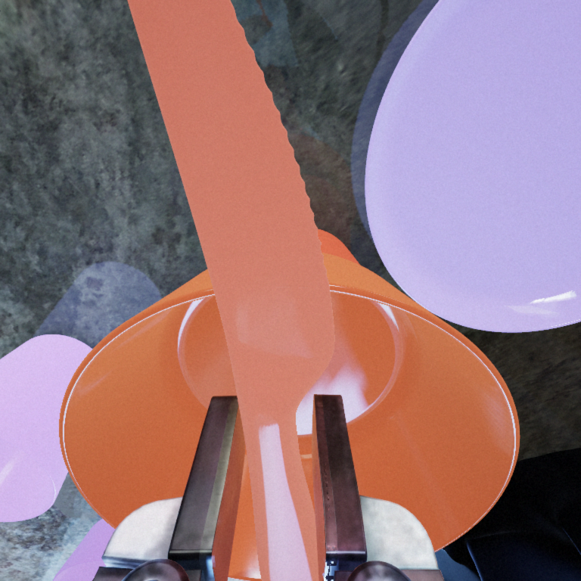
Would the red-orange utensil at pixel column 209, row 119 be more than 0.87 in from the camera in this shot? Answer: yes
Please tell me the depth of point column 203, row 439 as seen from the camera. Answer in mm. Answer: 79
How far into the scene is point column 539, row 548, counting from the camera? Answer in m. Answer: 0.324
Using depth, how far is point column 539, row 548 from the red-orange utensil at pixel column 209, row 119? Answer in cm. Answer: 43.9
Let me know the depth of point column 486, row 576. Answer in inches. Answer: 12.3
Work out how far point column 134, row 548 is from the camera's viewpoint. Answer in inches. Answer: 2.5
